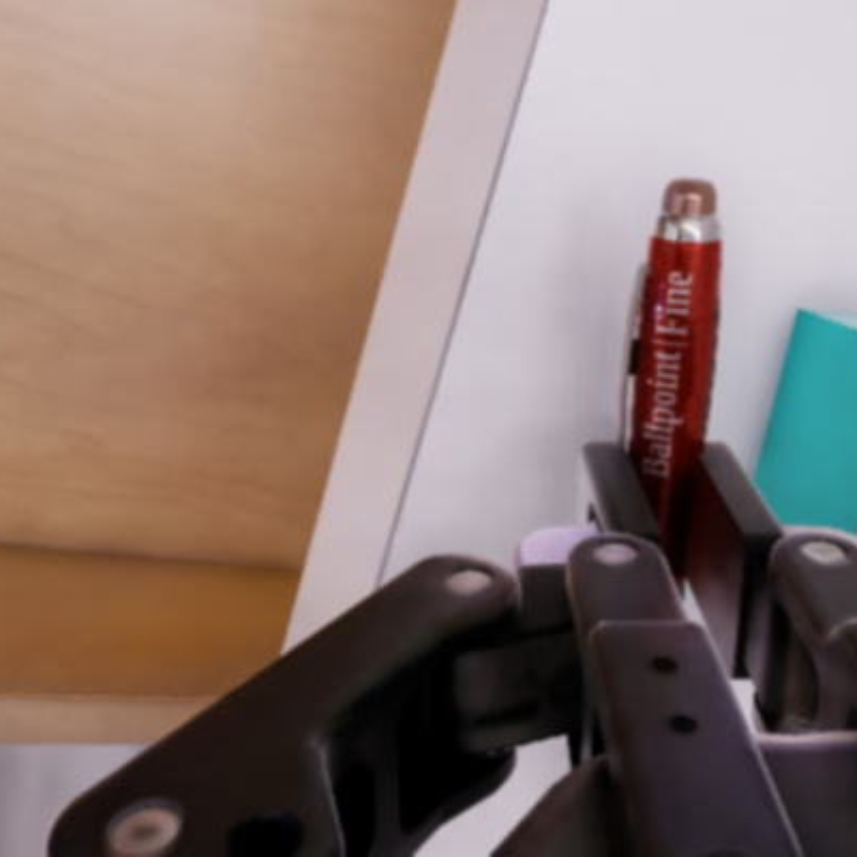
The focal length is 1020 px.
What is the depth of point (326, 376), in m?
0.335
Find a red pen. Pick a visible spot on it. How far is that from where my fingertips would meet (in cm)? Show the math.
Where the fingertips would meet: at (649, 494), depth ≈ 17.0 cm
Red pen: at (682, 341), depth ≈ 14.9 cm
Forward = object depth − fingertip depth = 14.9 − 17.0 = -2.1 cm
Right of the fingertips ≈ 0.1 cm
Down from the fingertips ≈ -2.4 cm
Total distance = √(forward² + right² + down²) = √((-2.1)² + 0.1² + (-2.4)²) = 3.2 cm
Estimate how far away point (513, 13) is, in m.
0.169
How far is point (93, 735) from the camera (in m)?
0.253
